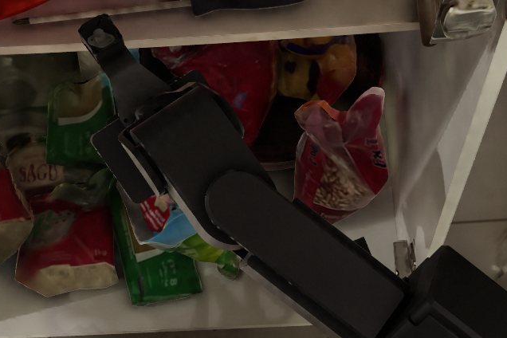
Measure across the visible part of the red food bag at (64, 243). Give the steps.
Physical size ≈ 13.0 cm
Opposite edges: (62, 183), (67, 291)
Size in pixels = √((67 − 62)² + (291 − 183)²) = 108 px
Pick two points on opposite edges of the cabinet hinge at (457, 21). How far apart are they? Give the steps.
Physical size ≈ 3.4 cm
Opposite edges: (435, 21), (494, 21)
Size in pixels = 494 − 435 = 59 px
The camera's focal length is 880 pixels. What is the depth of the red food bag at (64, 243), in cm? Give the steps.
Depth = focal length × physical size ÷ size in pixels = 880 × 13.0 ÷ 108 = 105.9 cm
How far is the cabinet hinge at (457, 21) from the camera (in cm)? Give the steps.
Depth = focal length × physical size ÷ size in pixels = 880 × 3.4 ÷ 59 = 50.7 cm
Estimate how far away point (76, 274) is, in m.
1.038
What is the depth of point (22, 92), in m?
1.116
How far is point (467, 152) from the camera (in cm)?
66.4
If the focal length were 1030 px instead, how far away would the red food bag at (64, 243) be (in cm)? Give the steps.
Depth = focal length × physical size ÷ size in pixels = 1030 × 13.0 ÷ 108 = 124.0 cm
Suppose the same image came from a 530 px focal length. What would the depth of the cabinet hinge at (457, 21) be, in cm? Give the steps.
Depth = focal length × physical size ÷ size in pixels = 530 × 3.4 ÷ 59 = 30.5 cm
